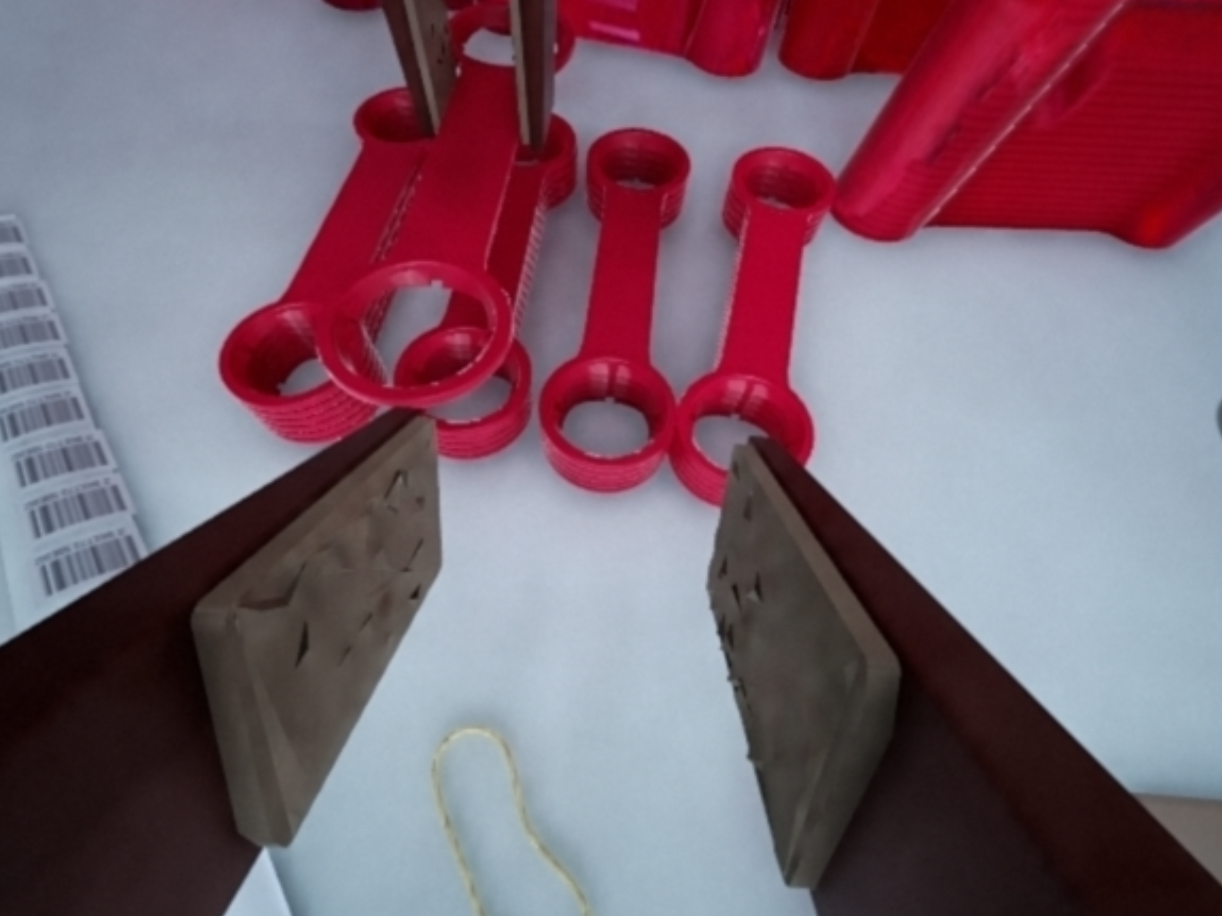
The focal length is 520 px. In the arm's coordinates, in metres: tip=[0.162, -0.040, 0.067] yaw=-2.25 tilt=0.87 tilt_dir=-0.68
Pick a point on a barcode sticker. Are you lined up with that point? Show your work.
Barcode sticker: at (113, 547)
Where the gripper would land if lowered straight down: (576, 619)
Gap right in the image: about -0.123 m
Gap up in the image: about 0.007 m
Image right, in the arm's axes = (cos(yaw), sin(yaw)) = (cos(-2.25), sin(-2.25)) = (-0.628, -0.778)
Image up, in the arm's axes = (-sin(yaw), cos(yaw)) = (0.778, -0.628)
Move = gap right * image right + gap up * image up = -0.123 * (-0.628, -0.778) + 0.007 * (0.778, -0.628) = (0.083, 0.091) m
Goal = tip + move = (0.162, -0.040) + (0.083, 0.091) = (0.245, 0.051) m
Distance to move = sqrt(0.083^2 + 0.091^2) = 0.123 m
Lined up (within 0.02 m)? 0.123 >= 0.02, so no
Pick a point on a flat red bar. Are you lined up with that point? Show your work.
Flat red bar: at (432, 230)
Where the gripper would land if lowered straight down: (576, 619)
Gap right in the image: about -0.041 m
Gap up in the image: about 0.073 m
Image right, in the arm's axes = (cos(yaw), sin(yaw)) = (cos(-2.25), sin(-2.25)) = (-0.628, -0.778)
Image up, in the arm's axes = (-sin(yaw), cos(yaw)) = (0.778, -0.628)
Move = gap right * image right + gap up * image up = -0.041 * (-0.628, -0.778) + 0.073 * (0.778, -0.628) = (0.083, -0.014) m
Goal = tip + move = (0.162, -0.040) + (0.083, -0.014) = (0.245, -0.054) m
Distance to move = sqrt(0.083^2 + (-0.014)^2) = 0.084 m
Lined up (within 0.02 m)? 0.084 >= 0.02, so no
